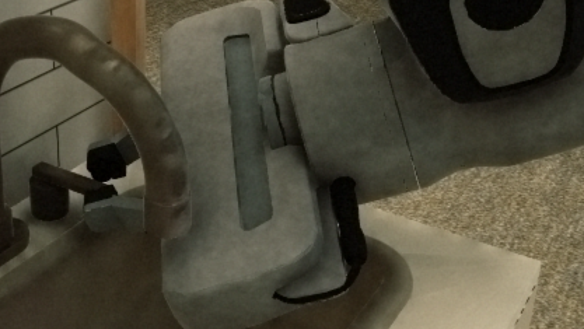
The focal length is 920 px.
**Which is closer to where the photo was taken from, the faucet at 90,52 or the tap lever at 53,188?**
faucet

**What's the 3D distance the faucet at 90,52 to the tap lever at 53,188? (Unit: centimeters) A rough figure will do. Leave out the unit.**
14

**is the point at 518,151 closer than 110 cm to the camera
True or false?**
True

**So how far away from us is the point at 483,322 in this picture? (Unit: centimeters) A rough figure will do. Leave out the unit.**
46

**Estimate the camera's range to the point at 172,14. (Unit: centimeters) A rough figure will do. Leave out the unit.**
233

